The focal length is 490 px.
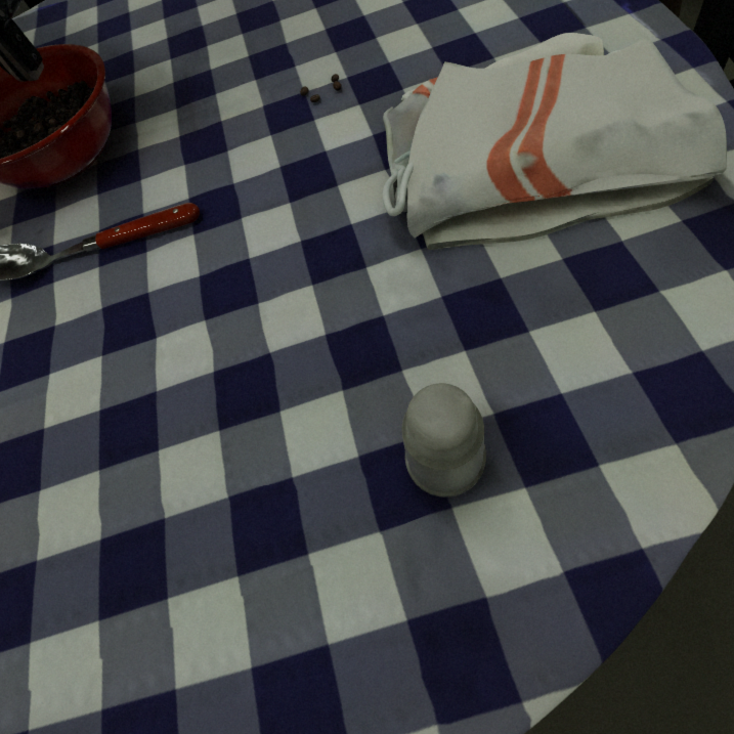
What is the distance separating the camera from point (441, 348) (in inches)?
12.09

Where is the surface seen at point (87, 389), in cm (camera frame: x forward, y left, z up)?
(34.5, 19.6, -1.6)

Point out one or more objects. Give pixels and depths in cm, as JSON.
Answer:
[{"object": "spoon", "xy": [31, 256], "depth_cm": 41.4}, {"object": "white towel", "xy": [514, 144], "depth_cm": 31.3}, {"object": "grey shaker", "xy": [451, 427], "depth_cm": 21.0}]

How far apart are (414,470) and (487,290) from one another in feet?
0.443

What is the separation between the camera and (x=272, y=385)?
1.045 ft

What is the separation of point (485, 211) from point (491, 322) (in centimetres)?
8.8

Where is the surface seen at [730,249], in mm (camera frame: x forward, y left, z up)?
(299, -226, 73)

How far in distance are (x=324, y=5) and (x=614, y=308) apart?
1.472ft

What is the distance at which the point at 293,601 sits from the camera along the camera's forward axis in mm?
258

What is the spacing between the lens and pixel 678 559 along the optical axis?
9.13 inches

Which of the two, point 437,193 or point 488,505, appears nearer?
point 488,505

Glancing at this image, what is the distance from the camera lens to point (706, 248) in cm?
30.3

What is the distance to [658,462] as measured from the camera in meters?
0.254

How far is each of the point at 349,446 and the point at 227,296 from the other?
0.151 metres

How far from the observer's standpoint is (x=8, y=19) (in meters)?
0.363

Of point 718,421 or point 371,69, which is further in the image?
point 371,69

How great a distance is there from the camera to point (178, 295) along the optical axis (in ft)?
1.208

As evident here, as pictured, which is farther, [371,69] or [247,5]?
[247,5]
